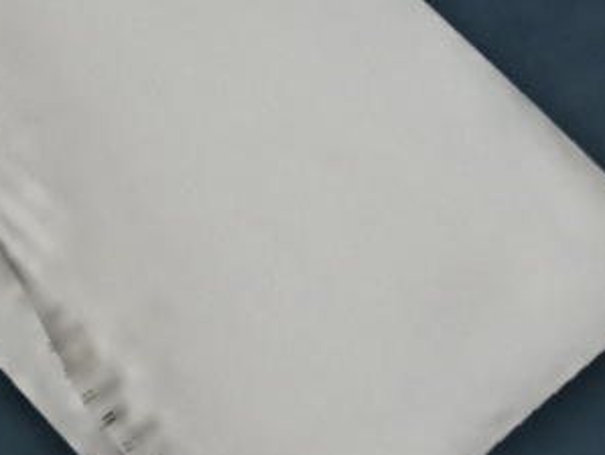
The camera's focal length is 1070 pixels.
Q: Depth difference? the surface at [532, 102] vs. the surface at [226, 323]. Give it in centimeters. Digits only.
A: 5
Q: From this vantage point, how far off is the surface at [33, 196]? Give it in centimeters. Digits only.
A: 29
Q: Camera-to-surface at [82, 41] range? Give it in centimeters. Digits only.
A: 30
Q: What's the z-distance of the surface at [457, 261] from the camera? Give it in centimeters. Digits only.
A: 29
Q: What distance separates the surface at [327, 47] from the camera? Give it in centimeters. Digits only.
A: 31
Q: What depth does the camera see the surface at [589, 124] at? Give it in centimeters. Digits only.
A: 32
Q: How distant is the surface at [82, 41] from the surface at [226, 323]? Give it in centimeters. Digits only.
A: 9
